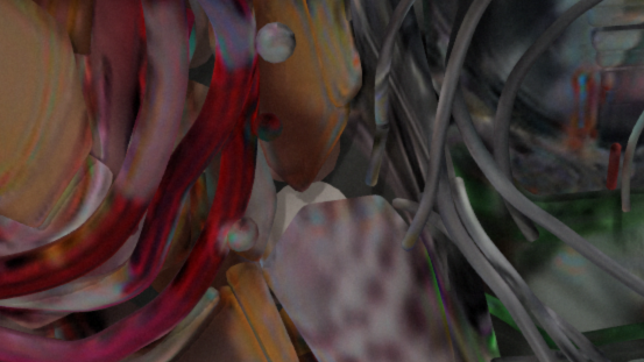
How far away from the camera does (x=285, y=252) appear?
1.147 feet

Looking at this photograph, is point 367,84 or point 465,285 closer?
point 465,285

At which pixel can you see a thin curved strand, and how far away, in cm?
[521, 199], 30.5 cm

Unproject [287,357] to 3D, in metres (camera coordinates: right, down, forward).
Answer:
(-0.009, 0.045, 0.344)

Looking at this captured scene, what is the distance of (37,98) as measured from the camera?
1.111 ft

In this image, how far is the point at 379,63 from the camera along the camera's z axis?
32.6 cm

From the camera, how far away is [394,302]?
1.131ft

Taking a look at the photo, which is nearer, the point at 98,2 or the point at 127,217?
the point at 127,217

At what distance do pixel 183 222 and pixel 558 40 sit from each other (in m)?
0.108

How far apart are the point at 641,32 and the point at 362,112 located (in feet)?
0.254

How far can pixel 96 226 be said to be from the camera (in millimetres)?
311

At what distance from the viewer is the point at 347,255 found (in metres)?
0.347

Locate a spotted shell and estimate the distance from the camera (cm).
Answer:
(381,357), 34.2 cm

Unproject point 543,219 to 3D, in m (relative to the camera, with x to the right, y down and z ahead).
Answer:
(0.049, 0.008, 0.305)

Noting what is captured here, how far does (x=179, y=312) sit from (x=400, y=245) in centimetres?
6.2

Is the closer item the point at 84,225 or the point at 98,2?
the point at 84,225

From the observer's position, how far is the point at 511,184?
1.001ft

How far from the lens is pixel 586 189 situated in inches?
14.58

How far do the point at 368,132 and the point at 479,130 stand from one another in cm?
3.2
